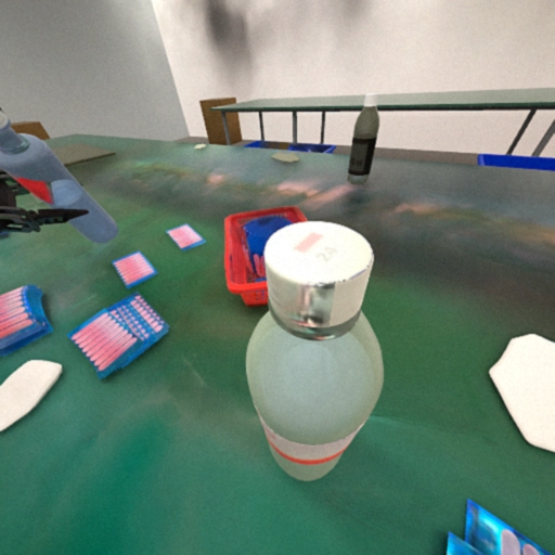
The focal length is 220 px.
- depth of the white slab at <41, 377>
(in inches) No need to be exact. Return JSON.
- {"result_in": 11}
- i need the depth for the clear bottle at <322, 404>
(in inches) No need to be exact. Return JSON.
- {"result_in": 3}
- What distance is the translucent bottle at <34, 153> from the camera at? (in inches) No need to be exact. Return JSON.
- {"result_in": 11}
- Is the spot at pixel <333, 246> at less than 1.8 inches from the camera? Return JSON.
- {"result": false}
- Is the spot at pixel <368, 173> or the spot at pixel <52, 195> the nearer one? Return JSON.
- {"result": "spot at pixel <52, 195>"}
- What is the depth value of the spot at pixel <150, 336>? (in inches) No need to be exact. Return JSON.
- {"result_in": 12}
